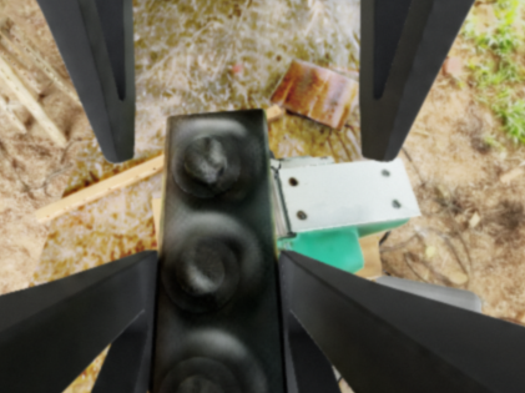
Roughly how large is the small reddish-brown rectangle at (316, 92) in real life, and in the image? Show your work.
True size: about 13.5 cm
Edges: (281, 77), (353, 109)
Apparent size = sqrt((353 - 281)^2 + (109 - 77)^2) = 79 px
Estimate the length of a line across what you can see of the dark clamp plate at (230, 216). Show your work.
True size: about 2.7 cm
Edges: (155, 282), (280, 282)
Apparent size = 280 - 155 = 125 px
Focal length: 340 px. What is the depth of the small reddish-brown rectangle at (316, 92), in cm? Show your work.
Distance = focal length * true size / apparent size = 340 * 13.5 / 79 = 58.1 cm
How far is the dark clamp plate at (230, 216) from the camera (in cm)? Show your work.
Distance = focal length * true size / apparent size = 340 * 2.7 / 125 = 7.3 cm
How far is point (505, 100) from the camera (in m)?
1.505
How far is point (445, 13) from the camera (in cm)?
6.4
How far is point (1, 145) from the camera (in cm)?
144.5
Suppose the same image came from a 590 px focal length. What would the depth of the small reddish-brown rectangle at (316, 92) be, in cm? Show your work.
Distance = focal length * true size / apparent size = 590 * 13.5 / 79 = 100.8 cm
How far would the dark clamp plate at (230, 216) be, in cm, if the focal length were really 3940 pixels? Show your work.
Distance = focal length * true size / apparent size = 3940 * 2.7 / 125 = 85.1 cm
